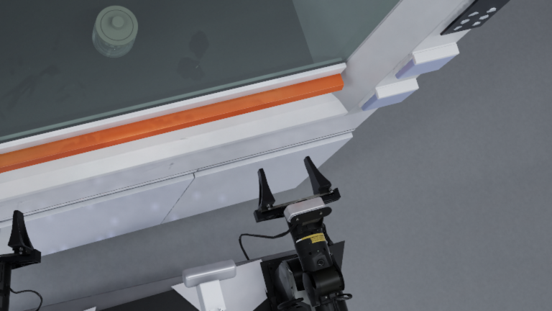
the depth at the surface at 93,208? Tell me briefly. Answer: I'd say 238 centimeters.
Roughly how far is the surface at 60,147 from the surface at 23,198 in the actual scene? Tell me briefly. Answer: The distance is about 22 centimeters.
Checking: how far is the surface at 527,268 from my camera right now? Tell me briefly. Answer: 320 centimeters.
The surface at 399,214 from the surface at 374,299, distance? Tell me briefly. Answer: My estimate is 25 centimeters.
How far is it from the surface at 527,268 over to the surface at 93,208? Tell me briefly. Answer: ~139 centimeters
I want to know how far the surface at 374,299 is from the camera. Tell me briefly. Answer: It's roughly 307 centimeters from the lens.
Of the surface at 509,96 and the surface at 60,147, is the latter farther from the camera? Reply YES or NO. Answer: NO
